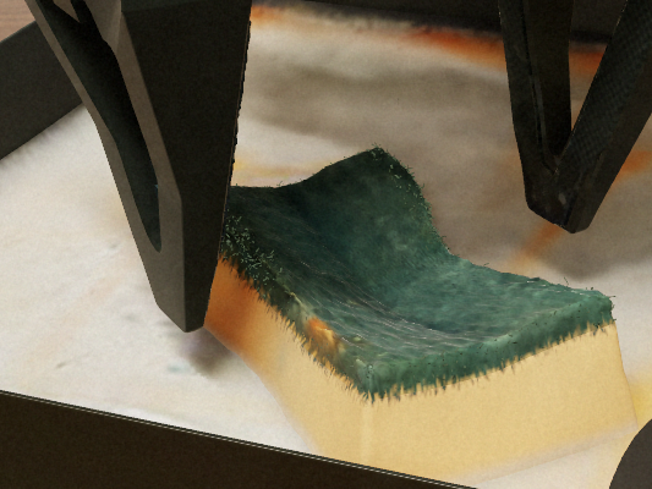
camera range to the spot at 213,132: 0.26 m
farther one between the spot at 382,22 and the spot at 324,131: the spot at 382,22
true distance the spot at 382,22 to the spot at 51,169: 0.13 m
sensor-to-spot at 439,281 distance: 0.32 m
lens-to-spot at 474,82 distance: 0.45 m
